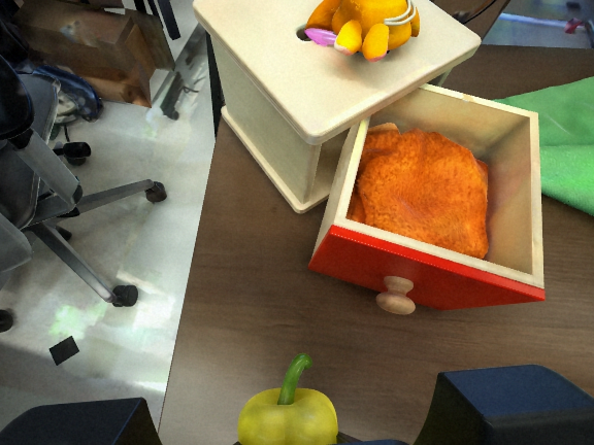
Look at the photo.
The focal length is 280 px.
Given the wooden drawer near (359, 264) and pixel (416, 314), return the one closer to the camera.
It looks like the wooden drawer near (359, 264) is nearer.

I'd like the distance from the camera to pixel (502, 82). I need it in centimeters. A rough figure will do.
I'd say 34 centimeters.

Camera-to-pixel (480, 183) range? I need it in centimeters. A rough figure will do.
Around 20 centimeters.

